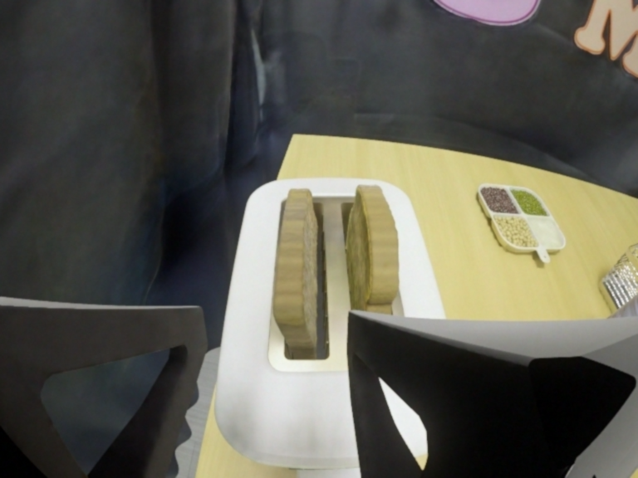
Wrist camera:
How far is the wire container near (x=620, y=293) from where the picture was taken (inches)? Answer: About 13.4 inches from the camera.
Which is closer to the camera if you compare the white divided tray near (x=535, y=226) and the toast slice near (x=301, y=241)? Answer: The toast slice is closer to the camera.
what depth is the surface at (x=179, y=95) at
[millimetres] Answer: The depth is 435 millimetres.
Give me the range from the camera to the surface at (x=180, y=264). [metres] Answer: 0.712 metres.
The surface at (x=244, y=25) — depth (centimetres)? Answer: I'd say 51.1 centimetres.
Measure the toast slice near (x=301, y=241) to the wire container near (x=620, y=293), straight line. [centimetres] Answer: Close to 61.5 centimetres.
